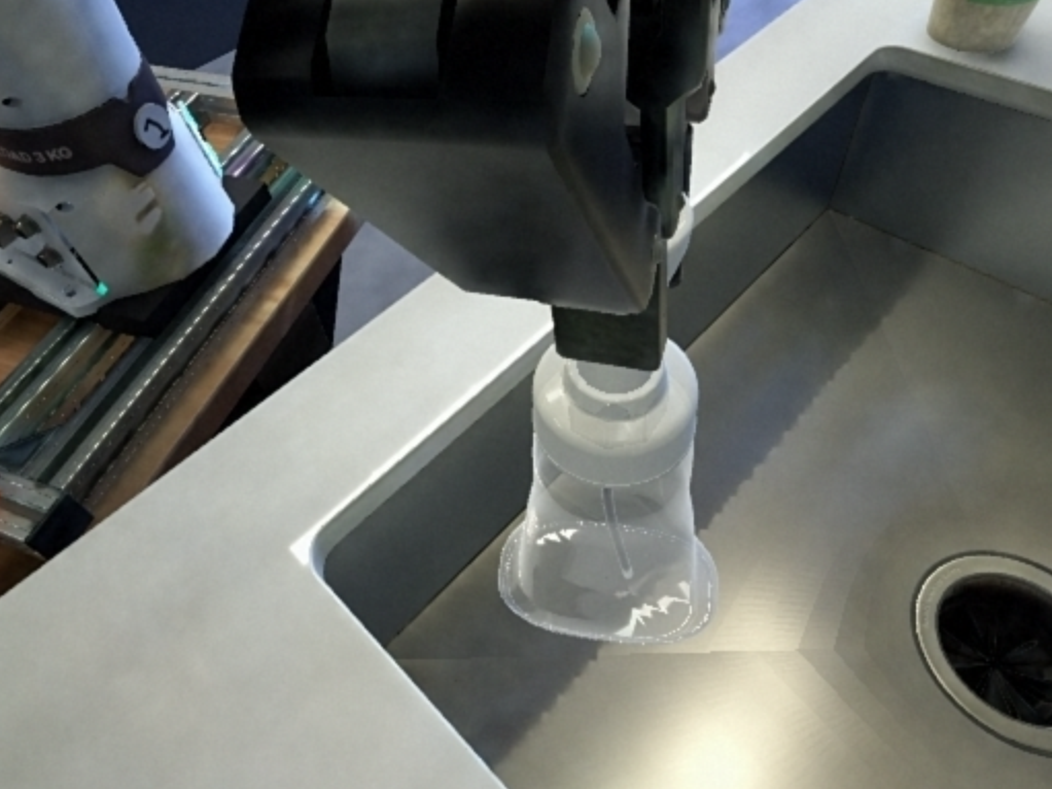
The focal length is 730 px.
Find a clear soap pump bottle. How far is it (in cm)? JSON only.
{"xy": [567, 532], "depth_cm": 20.1}
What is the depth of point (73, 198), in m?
0.50
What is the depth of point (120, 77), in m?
0.48
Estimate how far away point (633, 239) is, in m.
0.08
